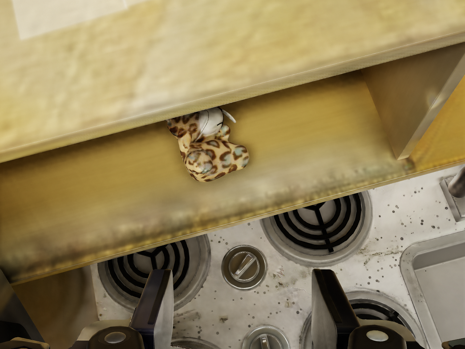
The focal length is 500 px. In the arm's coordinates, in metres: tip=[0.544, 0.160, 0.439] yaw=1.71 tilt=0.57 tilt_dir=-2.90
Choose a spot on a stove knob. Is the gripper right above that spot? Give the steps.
Stove knob: at (238, 268)
Going straight down, the gripper lands at: (259, 342)
Offset right in the picture ≈ -0.021 m
Offset up in the picture ≈ 0.079 m
Picture right, in the arm's axes = (cos(yaw), sin(yaw)) = (cos(1.71), sin(1.71)) = (-0.139, 0.990)
Picture up, in the arm's axes = (-sin(yaw), cos(yaw)) = (-0.990, -0.139)
Move = offset right × picture right + offset up × picture up = -0.021 × (-0.139, 0.990) + 0.079 × (-0.990, -0.139) = (-0.075, -0.032) m
Target = tip + move = (0.544, 0.160) + (-0.075, -0.032) = (0.469, 0.128) m
Distance to move = √((-0.075)² + (-0.032)²) = 0.082 m
Lined up (within 0.02 m)? 0.082 ≥ 0.02, so no
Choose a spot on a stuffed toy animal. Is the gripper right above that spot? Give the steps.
Stuffed toy animal: at (210, 156)
Going straight down, the gripper lands at: (259, 342)
Offset right in the picture ≈ -0.028 m
Offset up in the picture ≈ 0.112 m
Picture right, in the arm's axes = (cos(yaw), sin(yaw)) = (cos(1.71), sin(1.71)) = (-0.139, 0.990)
Picture up, in the arm's axes = (-sin(yaw), cos(yaw)) = (-0.990, -0.139)
Move = offset right × picture right + offset up × picture up = -0.028 × (-0.139, 0.990) + 0.112 × (-0.990, -0.139) = (-0.107, -0.043) m
Target = tip + move = (0.544, 0.160) + (-0.107, -0.043) = (0.437, 0.117) m
Distance to move = √((-0.107)² + (-0.043)²) = 0.115 m
Lined up (within 0.02 m)? 0.115 ≥ 0.02, so no
